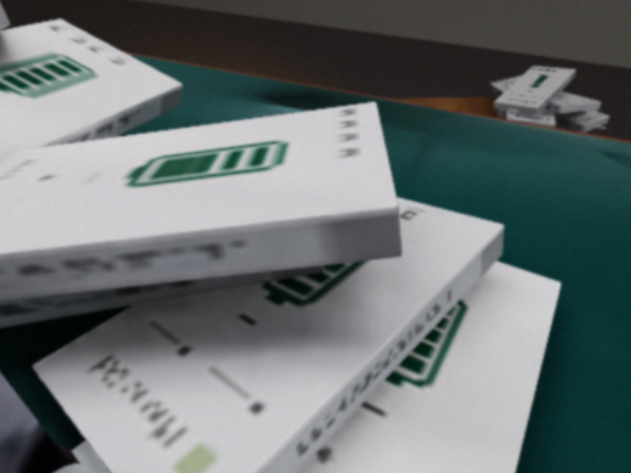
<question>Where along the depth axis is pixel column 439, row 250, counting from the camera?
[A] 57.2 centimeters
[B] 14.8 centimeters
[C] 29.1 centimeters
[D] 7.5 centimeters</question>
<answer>B</answer>
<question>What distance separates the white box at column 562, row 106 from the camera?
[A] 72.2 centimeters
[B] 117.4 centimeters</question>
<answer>A</answer>
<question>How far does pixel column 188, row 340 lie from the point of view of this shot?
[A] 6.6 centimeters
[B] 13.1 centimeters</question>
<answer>B</answer>
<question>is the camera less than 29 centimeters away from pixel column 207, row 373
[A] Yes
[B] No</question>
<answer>A</answer>
